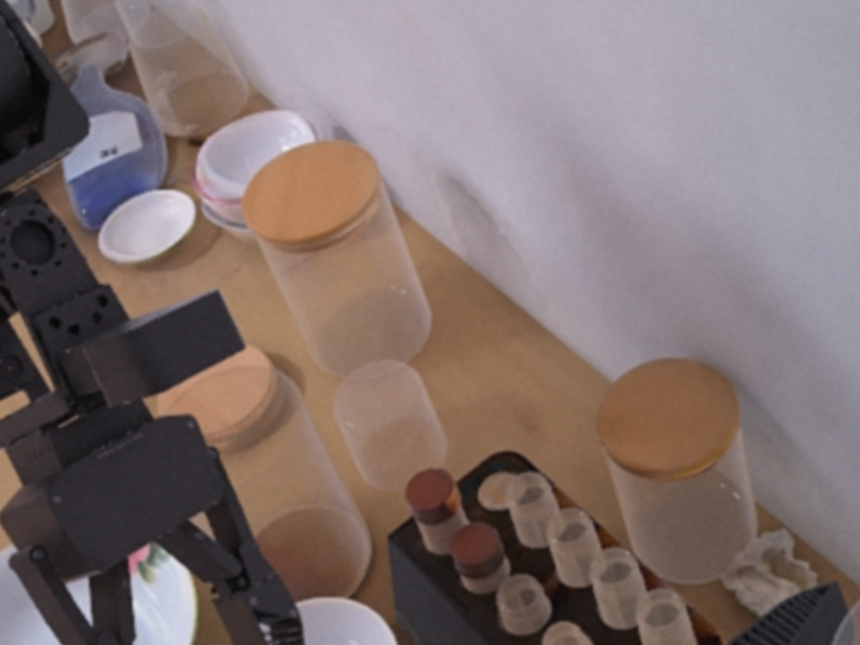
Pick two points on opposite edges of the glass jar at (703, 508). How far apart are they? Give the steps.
Real span: about 8.0 cm
Edges: (625, 524), (752, 498)
Span in the image = sqrt((752 - 625)^2 + (524 - 498)^2) = 130 px
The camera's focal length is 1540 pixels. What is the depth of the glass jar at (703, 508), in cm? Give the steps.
Depth = focal length * real span / span in the image = 1540 * 8.0 / 130 = 94.8 cm
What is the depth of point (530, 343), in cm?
116.0
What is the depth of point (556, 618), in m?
0.893
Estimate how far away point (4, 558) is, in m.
1.072
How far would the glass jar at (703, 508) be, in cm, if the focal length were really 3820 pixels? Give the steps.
Depth = focal length * real span / span in the image = 3820 * 8.0 / 130 = 235.1 cm
